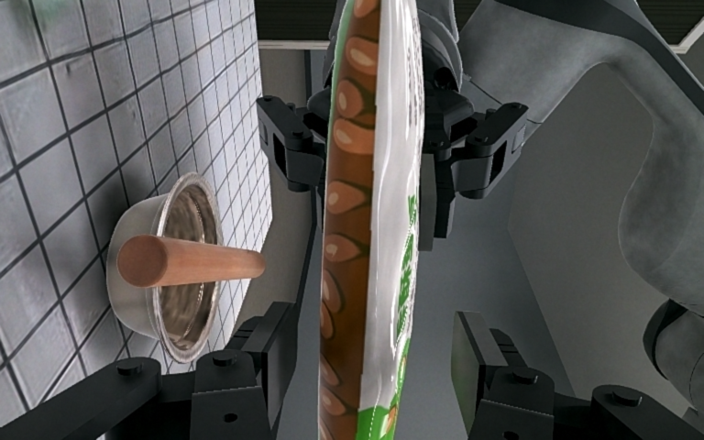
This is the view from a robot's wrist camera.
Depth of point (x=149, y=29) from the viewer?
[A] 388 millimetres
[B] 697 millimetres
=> [A] 388 millimetres
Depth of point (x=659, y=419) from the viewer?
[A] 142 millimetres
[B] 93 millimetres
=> [B] 93 millimetres
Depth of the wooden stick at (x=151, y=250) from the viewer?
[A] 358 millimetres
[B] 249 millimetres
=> [B] 249 millimetres
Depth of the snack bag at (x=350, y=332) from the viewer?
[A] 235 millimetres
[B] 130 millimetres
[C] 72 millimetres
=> [B] 130 millimetres
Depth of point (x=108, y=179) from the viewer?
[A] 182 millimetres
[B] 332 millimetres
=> [B] 332 millimetres
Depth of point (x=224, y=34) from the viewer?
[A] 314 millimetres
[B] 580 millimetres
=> [B] 580 millimetres
